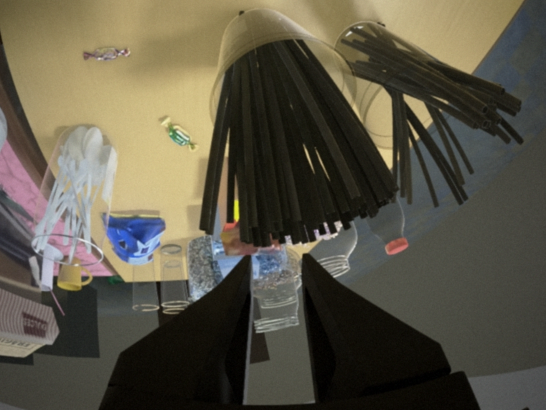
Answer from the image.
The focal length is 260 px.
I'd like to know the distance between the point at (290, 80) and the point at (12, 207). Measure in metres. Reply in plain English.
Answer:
Measured in 3D, the distance from the point at (290, 80) to the point at (12, 207) is 0.545 m.
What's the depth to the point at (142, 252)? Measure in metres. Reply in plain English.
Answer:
The distance between the lens and the point at (142, 252) is 0.459 m.
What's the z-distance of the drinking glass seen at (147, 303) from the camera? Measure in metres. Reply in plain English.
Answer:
The drinking glass seen at (147, 303) lies at roughly 0.538 m from the camera.
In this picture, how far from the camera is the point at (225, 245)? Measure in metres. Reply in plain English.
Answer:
The range from the camera to the point at (225, 245) is 0.420 m.
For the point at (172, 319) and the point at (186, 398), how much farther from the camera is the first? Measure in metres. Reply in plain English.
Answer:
Taking the point at (186, 398) as the reference, the point at (172, 319) is farther away by 0.023 m.
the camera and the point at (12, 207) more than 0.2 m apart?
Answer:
Yep
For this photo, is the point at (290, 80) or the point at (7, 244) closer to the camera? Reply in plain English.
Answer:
Comparing the point at (290, 80) with the point at (7, 244), the nearer to the camera is the point at (290, 80).
